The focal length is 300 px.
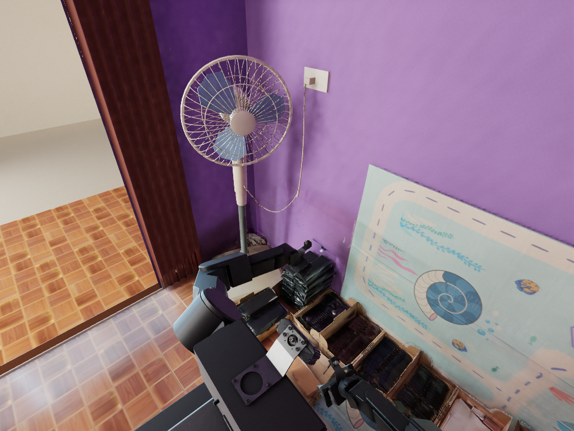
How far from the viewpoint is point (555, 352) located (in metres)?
0.836

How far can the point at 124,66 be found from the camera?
1.028 metres

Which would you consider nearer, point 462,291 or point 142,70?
point 462,291

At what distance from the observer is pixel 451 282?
995 millimetres

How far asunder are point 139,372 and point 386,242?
1143mm

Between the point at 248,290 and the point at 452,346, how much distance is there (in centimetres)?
92.7

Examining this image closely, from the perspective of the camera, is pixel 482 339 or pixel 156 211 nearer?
pixel 482 339

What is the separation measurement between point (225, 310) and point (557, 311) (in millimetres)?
870

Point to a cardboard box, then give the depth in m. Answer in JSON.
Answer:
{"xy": [411, 347], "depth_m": 1.270}

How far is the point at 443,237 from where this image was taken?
960 millimetres

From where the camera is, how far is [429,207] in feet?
3.153

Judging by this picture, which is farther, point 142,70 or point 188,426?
point 142,70

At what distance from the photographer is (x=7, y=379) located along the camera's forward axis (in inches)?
48.00

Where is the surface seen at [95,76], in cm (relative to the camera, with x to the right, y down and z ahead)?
(-62.7, -45.5, 97.7)

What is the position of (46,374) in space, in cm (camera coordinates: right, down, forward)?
(-99.7, 65.6, 123.8)

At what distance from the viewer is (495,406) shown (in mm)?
1090

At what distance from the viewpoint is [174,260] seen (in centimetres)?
153.6

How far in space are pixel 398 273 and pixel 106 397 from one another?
1.236m
